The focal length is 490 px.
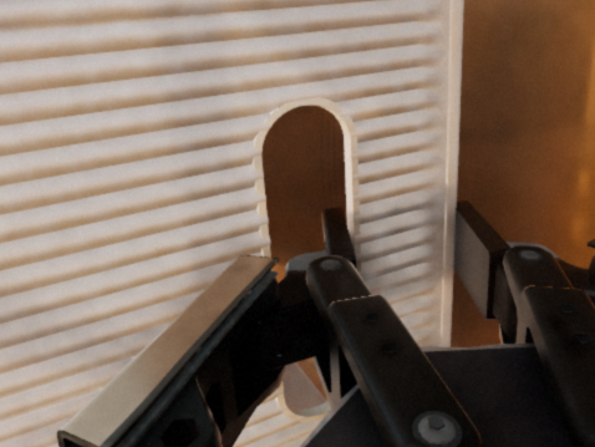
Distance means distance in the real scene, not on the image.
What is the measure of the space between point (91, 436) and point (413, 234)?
10.8cm

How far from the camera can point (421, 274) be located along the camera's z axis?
162 millimetres

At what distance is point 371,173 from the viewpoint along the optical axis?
0.461 feet

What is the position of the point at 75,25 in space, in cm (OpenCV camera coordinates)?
(-4.7, -4.2, 10.0)

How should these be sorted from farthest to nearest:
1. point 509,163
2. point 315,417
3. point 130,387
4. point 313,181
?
point 313,181 > point 509,163 > point 315,417 > point 130,387

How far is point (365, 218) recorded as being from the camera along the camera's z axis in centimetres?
14.5

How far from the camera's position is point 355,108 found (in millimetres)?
131

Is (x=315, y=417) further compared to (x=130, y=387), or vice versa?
(x=315, y=417)

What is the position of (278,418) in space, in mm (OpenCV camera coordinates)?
(-6, 60, 160)

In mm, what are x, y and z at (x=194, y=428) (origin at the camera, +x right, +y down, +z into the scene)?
(-16, 32, 83)

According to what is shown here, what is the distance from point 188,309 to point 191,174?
35 mm

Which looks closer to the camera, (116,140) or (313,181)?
(116,140)

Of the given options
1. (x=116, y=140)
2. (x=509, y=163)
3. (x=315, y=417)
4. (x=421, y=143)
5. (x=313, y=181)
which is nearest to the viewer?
(x=116, y=140)

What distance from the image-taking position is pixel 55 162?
106mm

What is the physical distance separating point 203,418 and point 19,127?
70 mm

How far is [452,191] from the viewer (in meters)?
0.155

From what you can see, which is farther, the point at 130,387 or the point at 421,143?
the point at 421,143

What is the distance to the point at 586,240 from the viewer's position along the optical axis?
0.259 meters

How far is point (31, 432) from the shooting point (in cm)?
12.8

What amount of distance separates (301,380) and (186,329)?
0.233 m

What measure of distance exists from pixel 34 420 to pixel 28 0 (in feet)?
0.320

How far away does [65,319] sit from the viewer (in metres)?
0.119

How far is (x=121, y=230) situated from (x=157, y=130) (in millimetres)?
25
